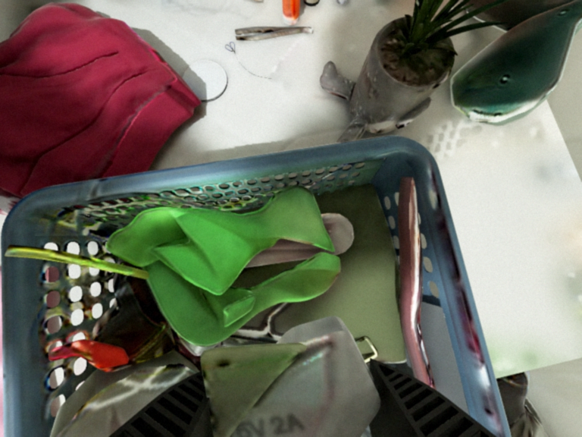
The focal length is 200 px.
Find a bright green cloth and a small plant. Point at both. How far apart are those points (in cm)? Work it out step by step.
Bright green cloth: pixel (203, 316), depth ≈ 12.7 cm
Small plant: pixel (392, 92), depth ≈ 15.7 cm
Difference across the image ≈ 21.3 cm
Depth difference = 15.7 - 12.7 = 3.0 cm
Distance = sqrt(difference across the image^2 + depth difference^2) = sqrt(21.3^2 + 3.0^2) = 21.5 cm
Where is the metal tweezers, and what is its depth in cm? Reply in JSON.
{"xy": [301, 29], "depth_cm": 22.5}
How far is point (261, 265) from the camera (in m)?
0.16
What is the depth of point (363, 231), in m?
0.17
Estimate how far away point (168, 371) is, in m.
0.14
